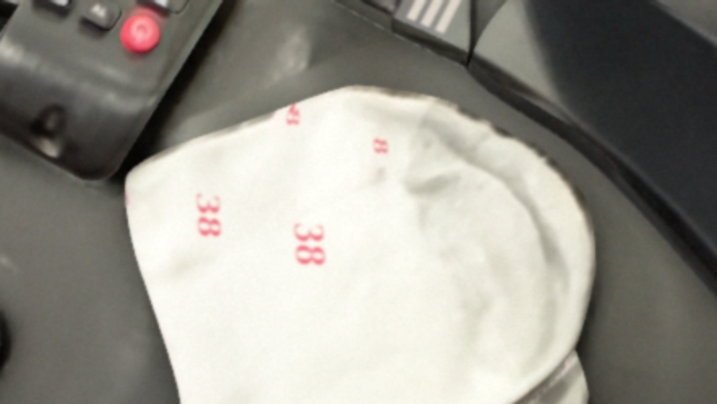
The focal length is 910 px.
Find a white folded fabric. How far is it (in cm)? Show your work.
Position in the image: (458, 283)
Edge pixels: (165, 343), (593, 235)
Size in the image = √((593 - 165)² + (343 - 235)²) = 441 px
Real size ≈ 11.9 cm
Depth = focal length · real size / size in the image = 910 · 11.9 / 441 = 24.6 cm
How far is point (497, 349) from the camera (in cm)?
22.9
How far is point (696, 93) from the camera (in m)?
0.26
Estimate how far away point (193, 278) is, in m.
0.25
